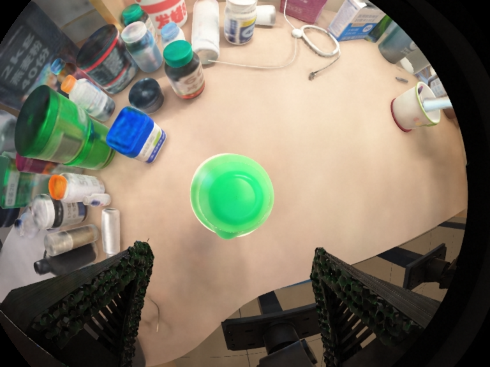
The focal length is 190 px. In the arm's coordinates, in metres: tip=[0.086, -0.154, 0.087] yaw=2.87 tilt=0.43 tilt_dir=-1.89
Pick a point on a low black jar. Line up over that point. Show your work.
Low black jar: pixel (140, 97)
Where the gripper would land: (230, 230)
Gap right in the image ~ -0.158 m
Gap up in the image ~ 0.178 m
Image right, in the arm's axes = (cos(yaw), sin(yaw)) = (cos(2.87), sin(2.87)) = (-0.963, 0.268)
Image up, in the arm's axes = (-sin(yaw), cos(yaw)) = (-0.268, -0.963)
Move = gap right * image right + gap up * image up = -0.158 * (-0.963, 0.268) + 0.178 * (-0.268, -0.963) = (0.104, -0.214) m
Target = tip + move = (0.086, -0.154) + (0.104, -0.214) = (0.190, -0.368) m
Length of the move = sqrt(0.104**2 + (-0.214)**2) = 0.238 m
Lined up before moving (within 0.02 m)? 0.238 >= 0.02, so no
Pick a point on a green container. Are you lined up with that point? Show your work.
Green container: pixel (76, 119)
Where the gripper would land: (230, 230)
Gap right in the image ~ -0.213 m
Gap up in the image ~ 0.117 m
Image right, in the arm's axes = (cos(yaw), sin(yaw)) = (cos(2.87), sin(2.87)) = (-0.963, 0.268)
Image up, in the arm's axes = (-sin(yaw), cos(yaw)) = (-0.268, -0.963)
Move = gap right * image right + gap up * image up = -0.213 * (-0.963, 0.268) + 0.117 * (-0.268, -0.963) = (0.174, -0.170) m
Target = tip + move = (0.086, -0.154) + (0.174, -0.170) = (0.260, -0.324) m
Length of the move = sqrt(0.174**2 + (-0.170)**2) = 0.243 m
Lined up (within 0.02 m)? 0.243 >= 0.02, so no
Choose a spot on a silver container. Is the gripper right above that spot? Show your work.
Silver container: pixel (109, 225)
Where the gripper would land: (230, 230)
Gap right in the image ~ -0.202 m
Gap up in the image ~ -0.032 m, ignoring height (the point only appears above the landing spot because of the viewpoint)
Image right, in the arm's axes = (cos(yaw), sin(yaw)) = (cos(2.87), sin(2.87)) = (-0.963, 0.268)
Image up, in the arm's axes = (-sin(yaw), cos(yaw)) = (-0.268, -0.963)
Move = gap right * image right + gap up * image up = -0.202 * (-0.963, 0.268) + (-0.032) * (-0.268, -0.963) = (0.203, -0.023) m
Target = tip + move = (0.086, -0.154) + (0.203, -0.023) = (0.289, -0.177) m
Length of the move = sqrt(0.203**2 + (-0.023)**2) = 0.204 m
Lined up (within 0.02 m)? 0.204 >= 0.02, so no
